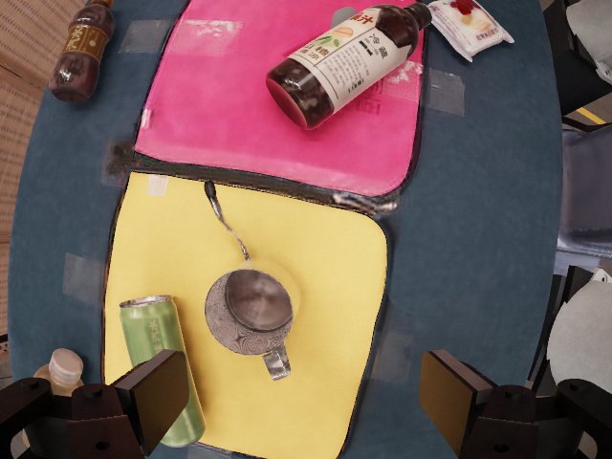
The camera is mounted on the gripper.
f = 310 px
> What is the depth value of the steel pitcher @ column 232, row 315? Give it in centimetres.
about 28.6 cm
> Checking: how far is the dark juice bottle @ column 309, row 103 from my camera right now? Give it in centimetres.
about 23.5 cm
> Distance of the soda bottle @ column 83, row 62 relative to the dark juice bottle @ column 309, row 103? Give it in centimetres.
about 26.8 cm
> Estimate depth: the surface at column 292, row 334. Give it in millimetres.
about 288 mm
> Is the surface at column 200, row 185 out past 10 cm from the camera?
yes
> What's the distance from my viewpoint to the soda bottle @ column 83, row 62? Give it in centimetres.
about 25.3 cm
